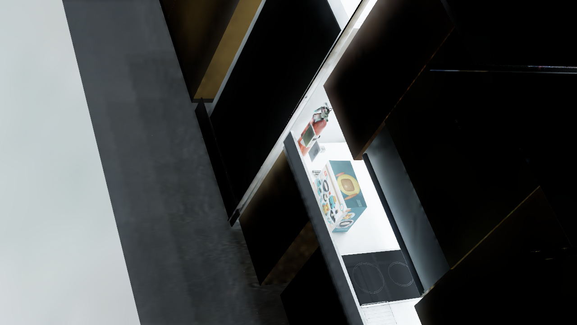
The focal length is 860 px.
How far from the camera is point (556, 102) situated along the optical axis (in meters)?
2.93

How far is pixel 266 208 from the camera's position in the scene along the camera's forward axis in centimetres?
487.0

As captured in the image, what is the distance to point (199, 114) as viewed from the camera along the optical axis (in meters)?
5.65

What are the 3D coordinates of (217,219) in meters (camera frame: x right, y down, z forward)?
(-0.434, 0.346, 5.268)

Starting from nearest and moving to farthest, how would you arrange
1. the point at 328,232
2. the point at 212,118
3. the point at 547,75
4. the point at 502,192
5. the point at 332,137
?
1. the point at 547,75
2. the point at 502,192
3. the point at 328,232
4. the point at 332,137
5. the point at 212,118

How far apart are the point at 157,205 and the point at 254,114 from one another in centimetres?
80.1

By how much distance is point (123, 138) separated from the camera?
5350mm

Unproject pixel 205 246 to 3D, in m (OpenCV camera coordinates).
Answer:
(-0.491, 0.496, 5.119)

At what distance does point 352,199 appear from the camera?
167.69 inches

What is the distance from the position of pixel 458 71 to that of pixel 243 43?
1994mm

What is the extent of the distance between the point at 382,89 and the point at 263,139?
125.4 cm

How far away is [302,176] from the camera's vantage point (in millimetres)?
4469

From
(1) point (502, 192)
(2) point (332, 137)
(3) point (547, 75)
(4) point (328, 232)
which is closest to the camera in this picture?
(3) point (547, 75)

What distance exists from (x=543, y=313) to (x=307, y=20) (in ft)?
6.68

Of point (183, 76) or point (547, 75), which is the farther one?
point (183, 76)

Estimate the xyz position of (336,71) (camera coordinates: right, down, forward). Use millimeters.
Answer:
(230, -438, 4162)

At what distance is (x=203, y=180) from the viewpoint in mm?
5398

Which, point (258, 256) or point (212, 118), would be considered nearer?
point (258, 256)

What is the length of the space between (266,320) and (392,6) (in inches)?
82.45

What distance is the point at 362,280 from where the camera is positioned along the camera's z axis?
4.28 metres

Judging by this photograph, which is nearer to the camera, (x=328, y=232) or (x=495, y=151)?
(x=495, y=151)

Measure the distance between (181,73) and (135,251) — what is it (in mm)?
1466

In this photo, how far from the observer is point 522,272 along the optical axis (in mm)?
3103
